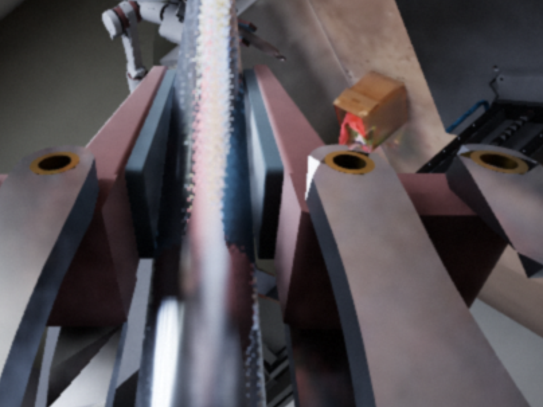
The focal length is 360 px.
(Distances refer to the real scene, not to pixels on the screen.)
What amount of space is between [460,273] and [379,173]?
0.02 meters

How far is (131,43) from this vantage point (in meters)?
0.74

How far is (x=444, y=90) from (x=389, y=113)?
2.703 ft

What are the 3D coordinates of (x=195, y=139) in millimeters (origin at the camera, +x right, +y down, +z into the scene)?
(-16, -13, 71)

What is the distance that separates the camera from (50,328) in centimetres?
58.3

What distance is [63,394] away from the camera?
0.05m

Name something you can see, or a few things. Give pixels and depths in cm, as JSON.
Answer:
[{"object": "brown box", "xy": [368, 98], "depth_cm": 171.0}, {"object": "long steel ladle", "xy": [210, 353], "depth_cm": 4.8}]

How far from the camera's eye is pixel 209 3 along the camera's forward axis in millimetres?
106

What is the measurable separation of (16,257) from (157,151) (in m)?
0.04

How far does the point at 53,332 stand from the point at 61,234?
68.1 centimetres

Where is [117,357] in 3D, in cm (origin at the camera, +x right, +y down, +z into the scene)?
(-2.3, 2.3, 5.1)

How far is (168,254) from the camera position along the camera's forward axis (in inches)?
2.25

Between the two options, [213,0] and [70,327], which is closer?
[70,327]

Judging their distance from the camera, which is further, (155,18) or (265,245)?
(155,18)

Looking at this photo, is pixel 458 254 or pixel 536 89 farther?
pixel 536 89

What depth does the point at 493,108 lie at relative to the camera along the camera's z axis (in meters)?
0.80

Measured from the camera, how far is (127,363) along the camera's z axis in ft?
1.39

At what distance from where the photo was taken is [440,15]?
2.657ft
